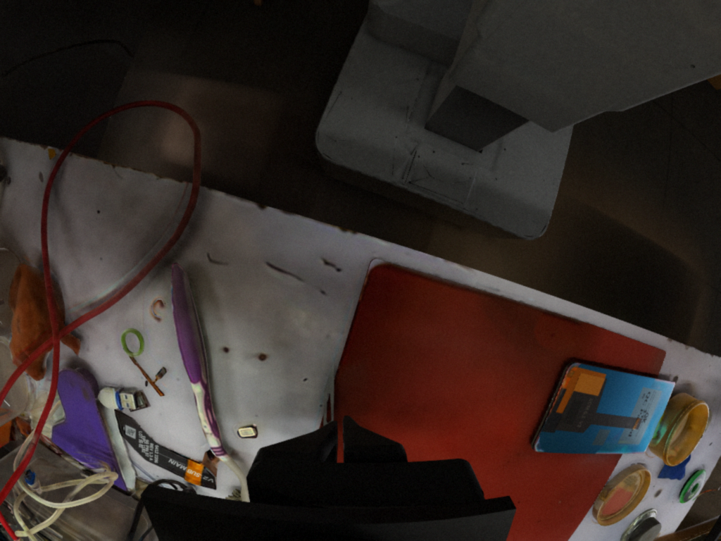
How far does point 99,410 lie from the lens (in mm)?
192

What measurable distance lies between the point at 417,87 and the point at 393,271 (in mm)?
567

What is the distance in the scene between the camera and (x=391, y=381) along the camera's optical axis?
0.648ft

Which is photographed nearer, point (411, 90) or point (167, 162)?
point (411, 90)

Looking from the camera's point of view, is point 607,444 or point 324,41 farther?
point 324,41

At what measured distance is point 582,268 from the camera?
930mm

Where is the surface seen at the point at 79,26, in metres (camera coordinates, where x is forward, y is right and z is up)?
(0.530, -0.674, 0.586)

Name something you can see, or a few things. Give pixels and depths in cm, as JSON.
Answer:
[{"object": "blue phone component", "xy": [610, 415], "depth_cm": 20.3}, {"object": "round yellow lid", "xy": [637, 483], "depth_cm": 22.5}, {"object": "red cable", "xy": [36, 439], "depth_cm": 13.4}]

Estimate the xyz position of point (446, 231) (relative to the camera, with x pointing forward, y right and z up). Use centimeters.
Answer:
(89.7, 22.1, 10.0)

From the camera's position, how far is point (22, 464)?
116mm

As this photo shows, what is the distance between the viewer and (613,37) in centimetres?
19.1

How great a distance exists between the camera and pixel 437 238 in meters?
0.897

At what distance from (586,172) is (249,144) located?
959 millimetres

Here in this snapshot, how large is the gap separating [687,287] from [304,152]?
4.721 feet

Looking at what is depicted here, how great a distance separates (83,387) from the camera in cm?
17.7

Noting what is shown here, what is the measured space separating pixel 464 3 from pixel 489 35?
27.4 cm

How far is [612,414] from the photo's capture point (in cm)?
20.4

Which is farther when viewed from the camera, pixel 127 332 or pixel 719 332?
pixel 719 332
